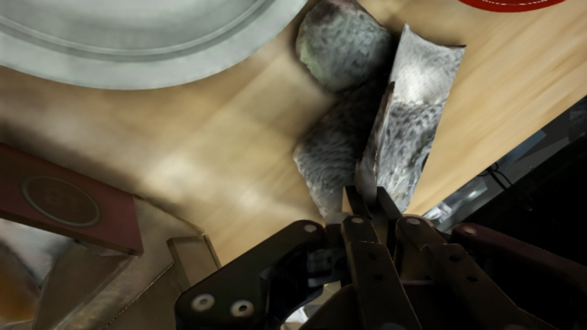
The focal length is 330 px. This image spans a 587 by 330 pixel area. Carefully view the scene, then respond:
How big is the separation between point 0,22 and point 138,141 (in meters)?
0.07

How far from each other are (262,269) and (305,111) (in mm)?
113

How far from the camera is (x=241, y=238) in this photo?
24.0 centimetres

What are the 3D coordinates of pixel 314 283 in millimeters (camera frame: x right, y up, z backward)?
(8, -42, -118)

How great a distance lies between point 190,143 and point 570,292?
0.16m

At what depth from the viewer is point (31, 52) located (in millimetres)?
102

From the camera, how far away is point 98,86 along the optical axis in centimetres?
11.7

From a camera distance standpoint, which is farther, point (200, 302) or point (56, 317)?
point (56, 317)

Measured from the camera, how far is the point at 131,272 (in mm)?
197

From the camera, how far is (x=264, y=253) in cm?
10.1

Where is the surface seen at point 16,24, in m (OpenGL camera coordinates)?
(-0.083, 0.042, -0.099)

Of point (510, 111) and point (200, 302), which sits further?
point (510, 111)

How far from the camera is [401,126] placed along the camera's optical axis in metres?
0.21

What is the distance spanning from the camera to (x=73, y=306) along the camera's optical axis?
0.15m

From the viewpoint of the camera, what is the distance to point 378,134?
0.489 feet

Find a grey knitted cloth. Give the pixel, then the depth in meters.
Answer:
(390, 147), 0.215 meters

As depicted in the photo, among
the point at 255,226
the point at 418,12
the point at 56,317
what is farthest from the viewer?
the point at 255,226

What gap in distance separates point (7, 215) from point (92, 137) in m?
0.05
